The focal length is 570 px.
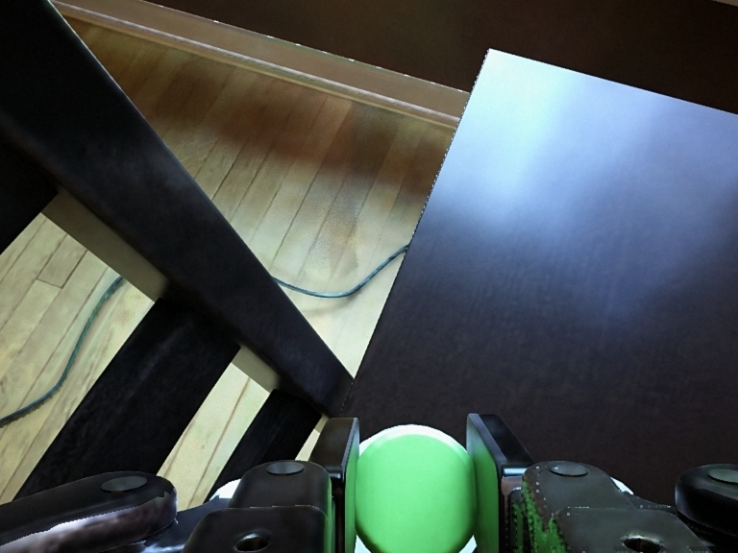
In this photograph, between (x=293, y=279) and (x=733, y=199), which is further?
(x=293, y=279)

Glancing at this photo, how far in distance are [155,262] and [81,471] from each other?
0.279 ft

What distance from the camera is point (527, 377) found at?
12.92 inches

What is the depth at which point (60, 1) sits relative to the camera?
1.529 metres

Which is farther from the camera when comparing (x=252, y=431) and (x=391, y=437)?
(x=252, y=431)

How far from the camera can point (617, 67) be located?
1.049m

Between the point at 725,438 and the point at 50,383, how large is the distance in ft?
3.749

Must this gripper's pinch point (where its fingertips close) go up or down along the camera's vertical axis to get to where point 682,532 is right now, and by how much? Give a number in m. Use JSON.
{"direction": "up", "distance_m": 0.019}

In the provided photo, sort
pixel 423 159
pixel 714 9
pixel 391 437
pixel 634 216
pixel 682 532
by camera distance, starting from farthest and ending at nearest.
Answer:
1. pixel 423 159
2. pixel 714 9
3. pixel 634 216
4. pixel 391 437
5. pixel 682 532

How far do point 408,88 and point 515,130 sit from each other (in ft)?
3.144

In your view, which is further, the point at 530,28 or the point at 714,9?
the point at 530,28

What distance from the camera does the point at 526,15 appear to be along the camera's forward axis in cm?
103.1

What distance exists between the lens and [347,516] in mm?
86

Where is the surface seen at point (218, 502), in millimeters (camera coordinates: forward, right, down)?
(79, -21, 31)

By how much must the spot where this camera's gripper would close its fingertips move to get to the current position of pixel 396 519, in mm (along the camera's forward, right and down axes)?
(-15, -4, 4)

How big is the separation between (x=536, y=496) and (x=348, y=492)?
3.3 cm

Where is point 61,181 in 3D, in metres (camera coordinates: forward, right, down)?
(0.167, -0.087, -0.027)

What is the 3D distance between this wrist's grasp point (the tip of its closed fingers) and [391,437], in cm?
1.4

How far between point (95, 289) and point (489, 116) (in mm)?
1027

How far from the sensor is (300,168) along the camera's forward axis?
1.302 metres

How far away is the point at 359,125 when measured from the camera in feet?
4.421

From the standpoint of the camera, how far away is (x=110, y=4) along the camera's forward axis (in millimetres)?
1458

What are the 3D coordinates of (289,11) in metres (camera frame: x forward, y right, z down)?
(1.251, -0.171, -0.579)

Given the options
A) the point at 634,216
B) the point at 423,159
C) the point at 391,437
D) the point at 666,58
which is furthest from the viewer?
the point at 423,159

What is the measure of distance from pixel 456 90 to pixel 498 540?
4.169 feet

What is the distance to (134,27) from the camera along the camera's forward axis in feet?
4.880

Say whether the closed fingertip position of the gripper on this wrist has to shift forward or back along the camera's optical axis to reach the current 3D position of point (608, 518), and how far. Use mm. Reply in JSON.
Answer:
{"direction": "back", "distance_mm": 70}
